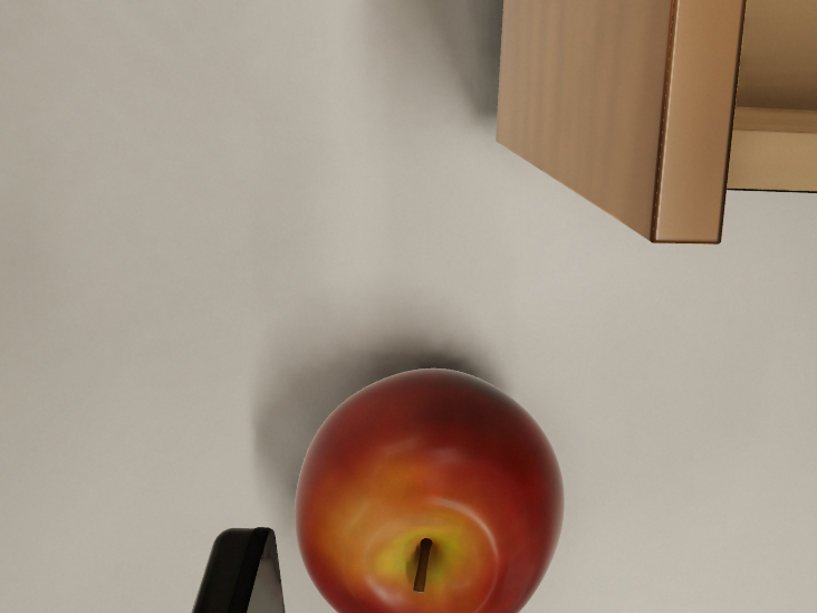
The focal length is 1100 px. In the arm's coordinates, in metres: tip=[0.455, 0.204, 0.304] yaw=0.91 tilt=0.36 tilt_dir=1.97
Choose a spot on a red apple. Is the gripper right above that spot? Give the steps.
Red apple: at (434, 537)
Where the gripper would land: (405, 218)
Gap right in the picture ≈ 0.000 m
Gap up in the picture ≈ -0.082 m
Picture right, in the arm's axes = (cos(yaw), sin(yaw)) = (cos(0.91), sin(0.91)) = (0.614, 0.790)
Picture up, in the arm's axes = (-sin(yaw), cos(yaw)) = (-0.790, 0.614)
Move = gap right × picture right + gap up × picture up = 0.000 × (0.614, 0.790) + (-0.082) × (-0.790, 0.614) = (0.065, -0.050) m
Target = tip + move = (0.455, 0.204) + (0.065, -0.050) = (0.520, 0.154) m
Distance to move = √(0.065² + (-0.050)²) = 0.082 m
Lined up (within 0.02 m)? 0.082 ≥ 0.02, so no
